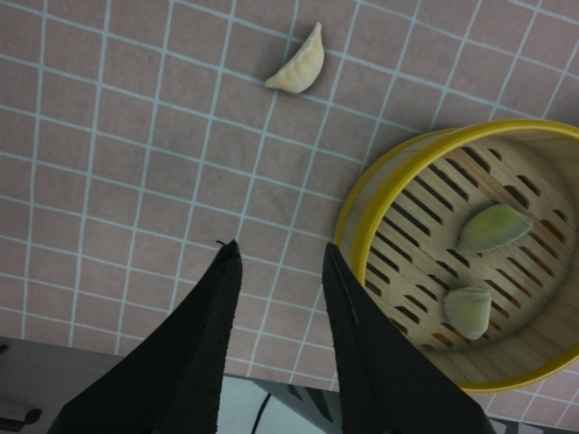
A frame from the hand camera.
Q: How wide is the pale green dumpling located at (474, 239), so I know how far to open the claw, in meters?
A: Looks like 0.031m.
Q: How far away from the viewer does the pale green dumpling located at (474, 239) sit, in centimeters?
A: The camera is 19.7cm from the pale green dumpling located at (474, 239).
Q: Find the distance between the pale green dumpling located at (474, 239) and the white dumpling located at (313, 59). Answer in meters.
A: My estimate is 0.191m.
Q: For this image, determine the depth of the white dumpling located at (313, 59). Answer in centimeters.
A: It's 18.1cm away.
